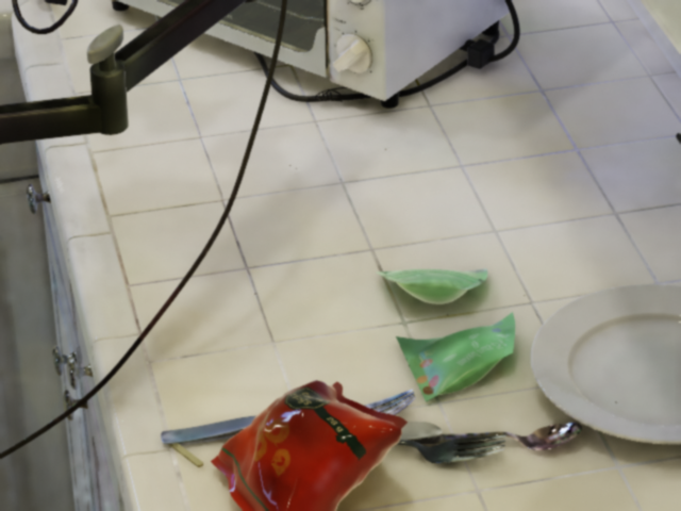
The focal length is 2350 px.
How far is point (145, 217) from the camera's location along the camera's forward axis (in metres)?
2.11

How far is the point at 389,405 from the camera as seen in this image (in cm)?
186.2

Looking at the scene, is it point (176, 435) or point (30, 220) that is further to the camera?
point (30, 220)

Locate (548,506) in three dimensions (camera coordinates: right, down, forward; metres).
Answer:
(0.157, 0.189, 1.772)

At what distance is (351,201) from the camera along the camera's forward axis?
6.963 ft

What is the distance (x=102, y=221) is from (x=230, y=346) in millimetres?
224

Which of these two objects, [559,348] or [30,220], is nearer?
[559,348]

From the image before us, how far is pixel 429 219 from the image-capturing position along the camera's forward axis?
6.873 ft

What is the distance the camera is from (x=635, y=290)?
6.418ft

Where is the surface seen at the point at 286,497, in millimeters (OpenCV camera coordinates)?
(-39, 177, 1719)

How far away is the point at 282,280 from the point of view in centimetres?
202.2

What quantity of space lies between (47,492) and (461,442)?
108.1cm

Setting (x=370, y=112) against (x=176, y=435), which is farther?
(x=370, y=112)

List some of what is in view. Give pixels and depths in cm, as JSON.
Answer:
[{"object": "fork", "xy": [439, 451], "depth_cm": 181.9}, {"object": "red snack bag", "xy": [331, 447], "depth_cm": 172.8}, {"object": "green packet", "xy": [417, 281], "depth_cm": 194.7}]

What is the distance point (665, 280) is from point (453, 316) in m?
0.19

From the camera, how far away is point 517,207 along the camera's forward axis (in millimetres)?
2109

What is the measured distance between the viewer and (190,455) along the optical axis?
1.82 metres

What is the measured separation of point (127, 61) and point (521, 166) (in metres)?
0.59
